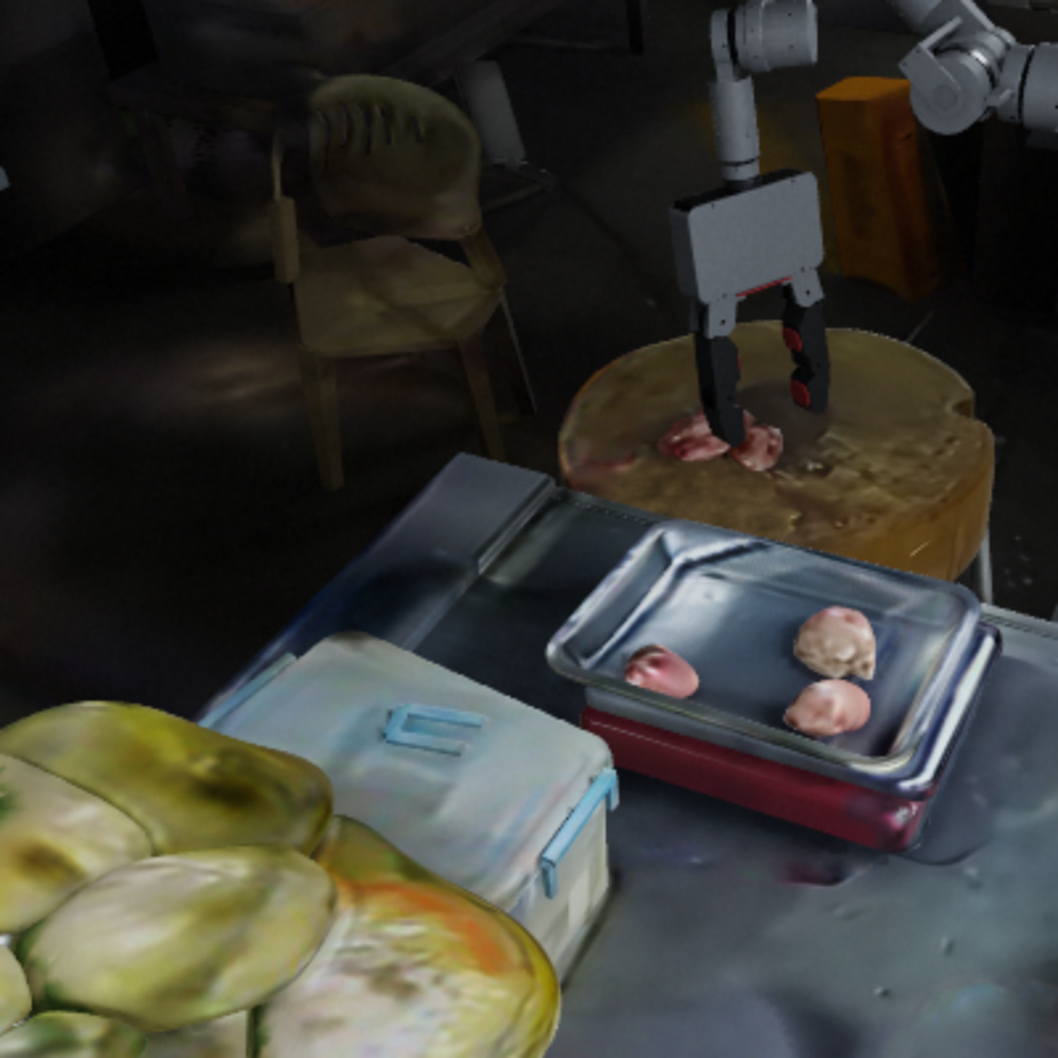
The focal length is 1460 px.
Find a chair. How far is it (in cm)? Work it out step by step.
Location: (345, 302)
Edge pixels: (291, 295), (497, 252)
Apparent size = √((497 - 291)² + (295 - 252)²) = 210 px
Real size ≈ 47.4 cm
Depth = focal length · real size / apparent size = 1460 · 47.4 / 210 = 329.5 cm
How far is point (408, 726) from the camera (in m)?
1.29
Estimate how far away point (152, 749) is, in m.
1.12
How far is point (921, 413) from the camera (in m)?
2.05
